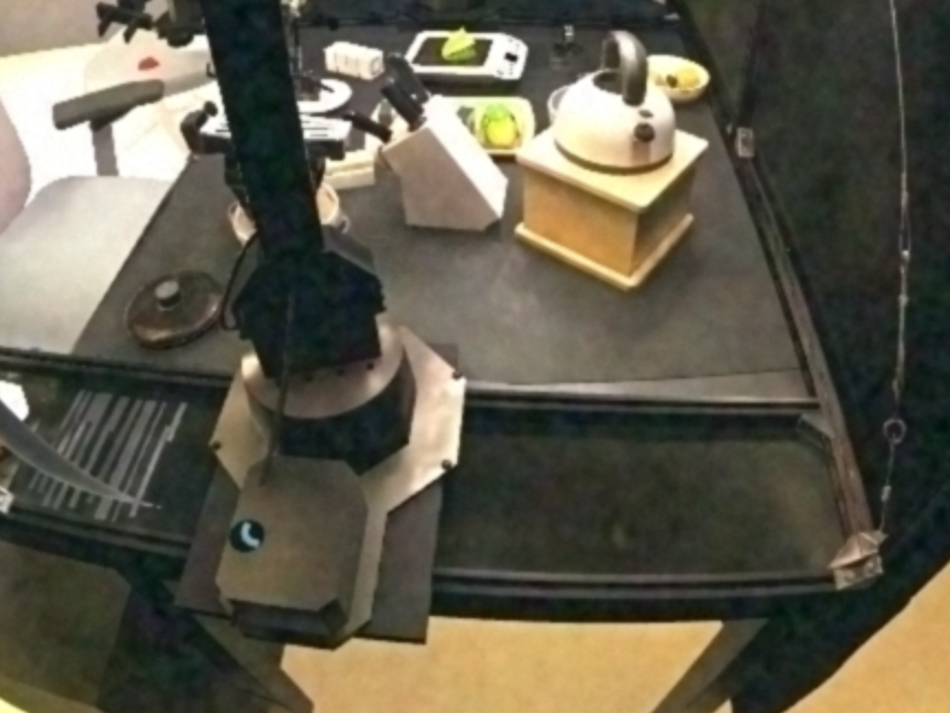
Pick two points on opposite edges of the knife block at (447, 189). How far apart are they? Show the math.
Physical size ≈ 15.4 cm
Opposite edges: (394, 119), (478, 230)
Size in pixels = sqrt((478 - 394)^2 + (230 - 119)^2) = 139 px
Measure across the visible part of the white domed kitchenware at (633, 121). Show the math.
Physical size ≈ 11.9 cm
Opposite edges: (576, 81), (674, 150)
Size in pixels = sqrt((674 - 576)^2 + (150 - 81)^2) = 120 px
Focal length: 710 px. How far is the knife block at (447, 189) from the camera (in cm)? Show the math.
Depth = focal length * physical size / size in pixels = 710 * 15.4 / 139 = 78.7 cm
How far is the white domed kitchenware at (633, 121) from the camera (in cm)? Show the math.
Depth = focal length * physical size / size in pixels = 710 * 11.9 / 120 = 70.4 cm
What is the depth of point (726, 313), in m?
0.687
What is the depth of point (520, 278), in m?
0.735
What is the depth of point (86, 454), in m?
0.577
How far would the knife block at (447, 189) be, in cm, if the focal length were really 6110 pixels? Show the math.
Depth = focal length * physical size / size in pixels = 6110 * 15.4 / 139 = 676.9 cm
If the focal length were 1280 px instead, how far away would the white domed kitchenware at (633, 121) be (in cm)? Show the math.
Depth = focal length * physical size / size in pixels = 1280 * 11.9 / 120 = 126.9 cm
